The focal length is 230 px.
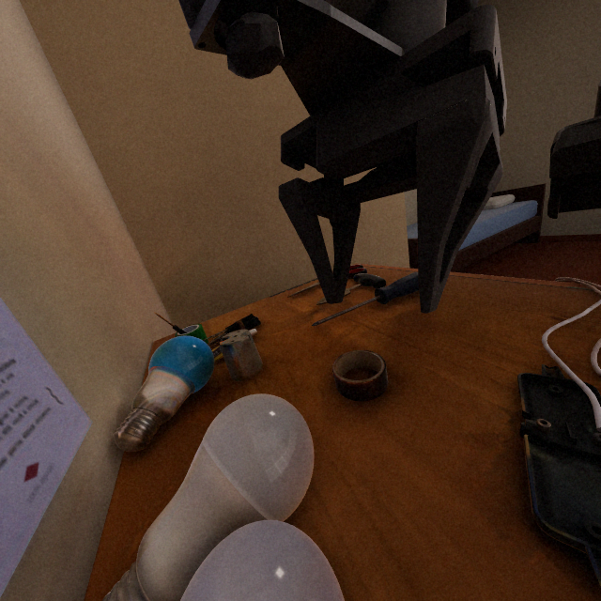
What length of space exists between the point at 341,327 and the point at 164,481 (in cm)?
21.4

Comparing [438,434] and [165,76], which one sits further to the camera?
[165,76]

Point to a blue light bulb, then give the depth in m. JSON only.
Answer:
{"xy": [183, 358], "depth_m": 0.209}

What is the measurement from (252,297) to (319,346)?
550 mm

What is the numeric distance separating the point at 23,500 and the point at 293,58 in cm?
20.9

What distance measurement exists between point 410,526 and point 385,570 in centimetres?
2.0

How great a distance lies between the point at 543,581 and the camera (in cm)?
8.2

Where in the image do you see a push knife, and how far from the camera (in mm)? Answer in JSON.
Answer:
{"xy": [372, 282], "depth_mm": 381}

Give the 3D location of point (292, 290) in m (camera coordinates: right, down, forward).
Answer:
(-0.017, -0.021, 0.485)

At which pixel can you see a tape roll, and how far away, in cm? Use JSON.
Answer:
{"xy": [363, 386], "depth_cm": 16.8}

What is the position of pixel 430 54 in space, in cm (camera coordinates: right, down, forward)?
(4.6, -8.7, 8.2)

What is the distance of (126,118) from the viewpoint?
544 millimetres

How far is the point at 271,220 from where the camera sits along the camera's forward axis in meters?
0.75

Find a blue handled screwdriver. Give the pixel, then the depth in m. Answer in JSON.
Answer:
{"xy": [406, 282], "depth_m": 0.320}

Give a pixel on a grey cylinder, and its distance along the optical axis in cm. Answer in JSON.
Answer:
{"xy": [243, 360], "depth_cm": 22.7}

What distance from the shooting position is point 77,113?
506 mm

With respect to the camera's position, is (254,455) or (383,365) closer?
(254,455)

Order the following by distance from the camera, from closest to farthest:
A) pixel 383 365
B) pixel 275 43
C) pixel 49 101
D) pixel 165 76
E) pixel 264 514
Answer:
pixel 275 43 < pixel 264 514 < pixel 383 365 < pixel 49 101 < pixel 165 76

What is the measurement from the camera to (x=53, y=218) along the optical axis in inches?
8.88

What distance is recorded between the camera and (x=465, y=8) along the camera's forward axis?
114mm

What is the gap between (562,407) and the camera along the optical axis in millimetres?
132

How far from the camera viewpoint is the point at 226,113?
0.63 m
